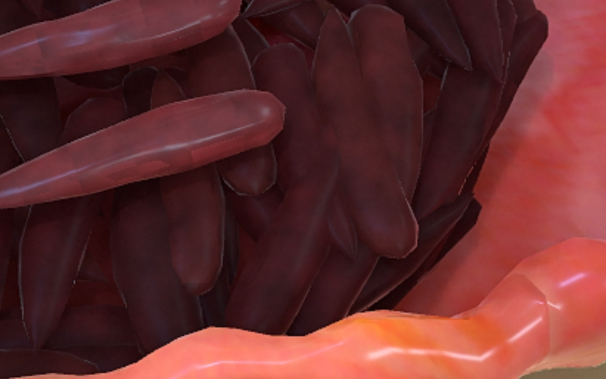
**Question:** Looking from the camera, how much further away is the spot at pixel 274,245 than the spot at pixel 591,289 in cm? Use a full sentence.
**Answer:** The spot at pixel 274,245 sits deeper in the scene than the spot at pixel 591,289, by 3.8 cm.

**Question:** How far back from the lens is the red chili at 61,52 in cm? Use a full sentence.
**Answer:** The image puts the red chili at 61,52 at a depth of 18.5 cm.

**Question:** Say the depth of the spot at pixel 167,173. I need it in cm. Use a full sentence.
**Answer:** The estimated depth of the spot at pixel 167,173 from the camera is 17.8 cm.

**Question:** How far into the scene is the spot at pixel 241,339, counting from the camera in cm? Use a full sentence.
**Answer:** From the lens, the spot at pixel 241,339 is about 13.6 cm away.

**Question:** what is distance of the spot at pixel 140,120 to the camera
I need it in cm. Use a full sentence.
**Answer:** The depth of the spot at pixel 140,120 is 17.8 cm.

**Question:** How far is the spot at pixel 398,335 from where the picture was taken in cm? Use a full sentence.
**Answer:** From the viewpoint of this photo, the spot at pixel 398,335 is 13.4 cm away.

